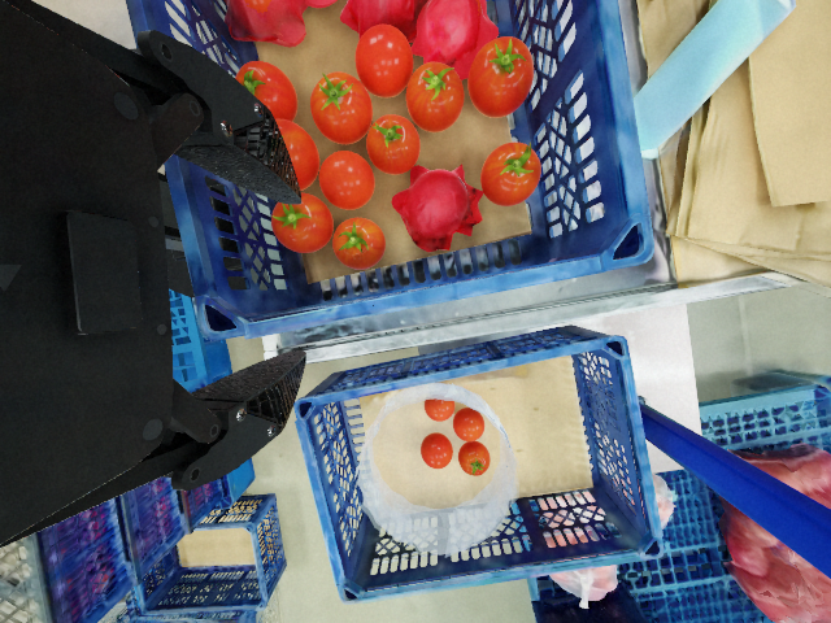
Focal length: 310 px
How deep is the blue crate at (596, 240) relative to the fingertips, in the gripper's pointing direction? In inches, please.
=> 3.6 inches
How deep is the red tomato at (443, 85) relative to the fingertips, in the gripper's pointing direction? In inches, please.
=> 4.8 inches
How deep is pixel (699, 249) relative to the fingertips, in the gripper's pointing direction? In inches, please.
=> 8.1 inches
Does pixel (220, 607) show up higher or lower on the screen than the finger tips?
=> Lower
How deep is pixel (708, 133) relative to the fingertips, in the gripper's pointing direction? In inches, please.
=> 7.6 inches
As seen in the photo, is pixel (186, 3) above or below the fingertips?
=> Above
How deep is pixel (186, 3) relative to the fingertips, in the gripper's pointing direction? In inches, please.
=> 3.4 inches
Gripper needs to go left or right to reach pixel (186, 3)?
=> Left
